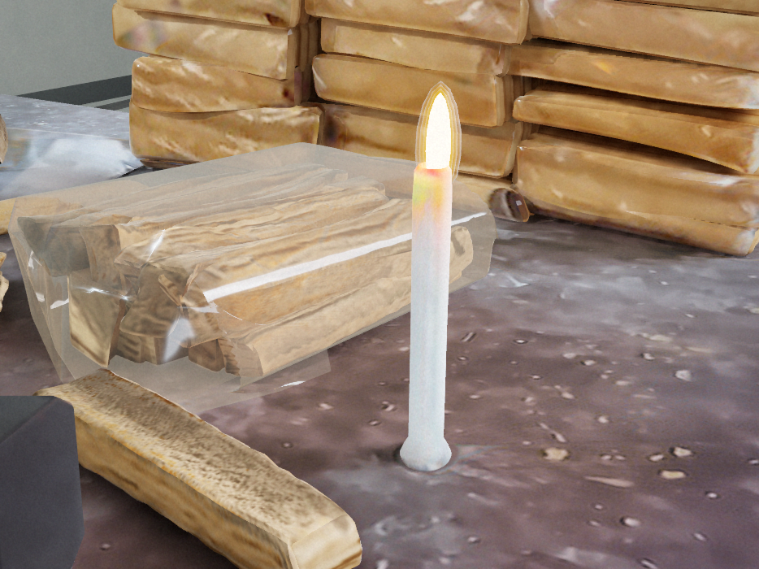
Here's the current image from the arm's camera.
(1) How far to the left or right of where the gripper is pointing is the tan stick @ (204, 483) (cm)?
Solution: I'd say 8.6 centimetres left.
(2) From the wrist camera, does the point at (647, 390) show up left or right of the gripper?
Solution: Right, I think.
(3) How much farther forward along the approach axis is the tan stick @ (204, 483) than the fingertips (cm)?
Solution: It's 27.7 centimetres.
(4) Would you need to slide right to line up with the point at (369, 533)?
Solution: no
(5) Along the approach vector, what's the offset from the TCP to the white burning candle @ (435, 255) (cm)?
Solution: I'd say 31.4 centimetres.
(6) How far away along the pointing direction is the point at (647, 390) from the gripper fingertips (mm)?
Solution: Approx. 418 millimetres.
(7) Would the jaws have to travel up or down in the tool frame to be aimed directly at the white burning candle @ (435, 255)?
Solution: You'd move down.
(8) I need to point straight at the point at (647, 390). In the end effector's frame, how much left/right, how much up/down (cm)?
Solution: The gripper should go 12.4 centimetres right and 10.9 centimetres down.
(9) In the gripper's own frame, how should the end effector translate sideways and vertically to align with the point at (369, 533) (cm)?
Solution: The alignment correction needed for the point at (369, 533) in the tool frame is 2.1 centimetres left and 13.2 centimetres down.
